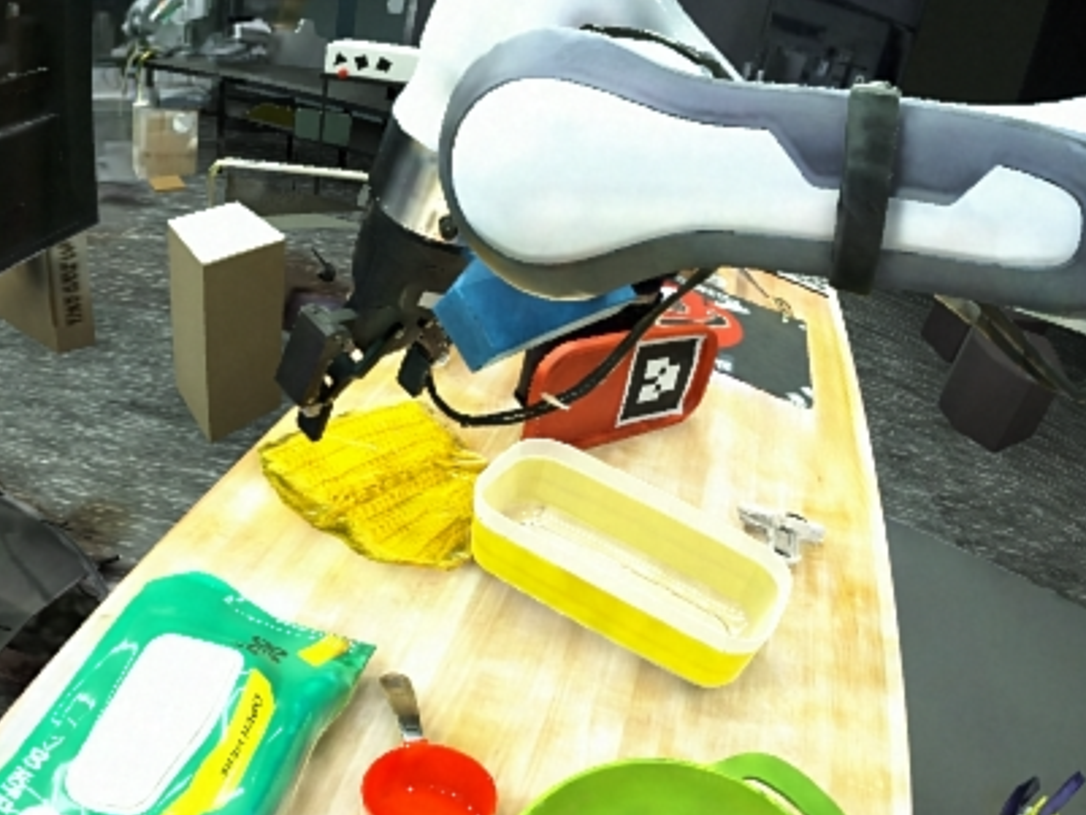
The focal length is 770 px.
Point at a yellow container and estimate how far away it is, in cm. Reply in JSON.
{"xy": [732, 594], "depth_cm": 58.8}
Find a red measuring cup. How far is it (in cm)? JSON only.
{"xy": [413, 789], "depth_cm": 43.1}
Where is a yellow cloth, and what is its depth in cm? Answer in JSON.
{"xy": [415, 491], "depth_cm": 63.6}
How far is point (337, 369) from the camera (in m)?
0.449
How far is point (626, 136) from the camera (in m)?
0.215
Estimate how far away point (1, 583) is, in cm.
134.7
